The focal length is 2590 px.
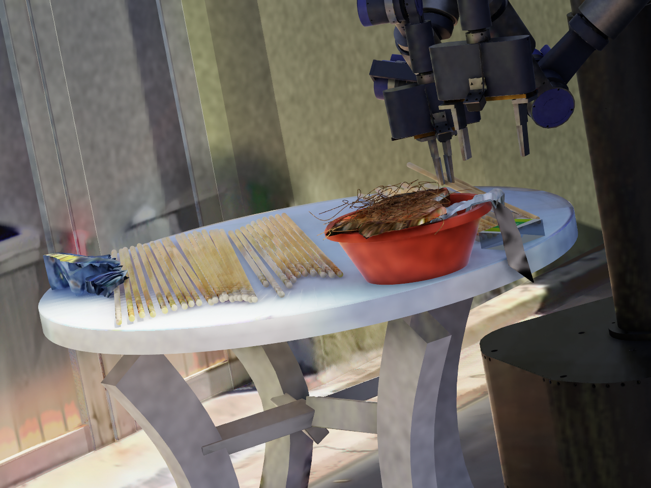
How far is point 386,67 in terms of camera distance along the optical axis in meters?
4.740

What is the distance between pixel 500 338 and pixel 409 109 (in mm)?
546

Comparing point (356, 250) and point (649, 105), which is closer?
point (356, 250)

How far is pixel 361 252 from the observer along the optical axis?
3940 mm

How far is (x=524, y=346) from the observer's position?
15.315ft

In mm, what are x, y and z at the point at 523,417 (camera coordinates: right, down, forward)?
(348, 305, 4563)

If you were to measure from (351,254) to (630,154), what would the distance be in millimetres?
738

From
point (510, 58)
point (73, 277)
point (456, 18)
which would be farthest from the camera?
point (456, 18)

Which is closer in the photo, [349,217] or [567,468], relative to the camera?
[349,217]

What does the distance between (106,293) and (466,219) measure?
2.267 ft

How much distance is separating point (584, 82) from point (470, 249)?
2.131 feet

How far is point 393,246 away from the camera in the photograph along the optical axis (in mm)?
3905

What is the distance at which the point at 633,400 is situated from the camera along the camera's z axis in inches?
170.07

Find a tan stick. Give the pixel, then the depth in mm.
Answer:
(247, 225), 4605 mm

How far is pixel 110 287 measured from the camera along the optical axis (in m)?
4.242

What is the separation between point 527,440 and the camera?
4569 millimetres

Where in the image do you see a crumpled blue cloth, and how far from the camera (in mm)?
[71,274], 4289 mm

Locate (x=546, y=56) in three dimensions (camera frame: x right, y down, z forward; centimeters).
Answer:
(35.3, -29.9, 413.1)

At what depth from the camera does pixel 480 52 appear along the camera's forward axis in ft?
12.767
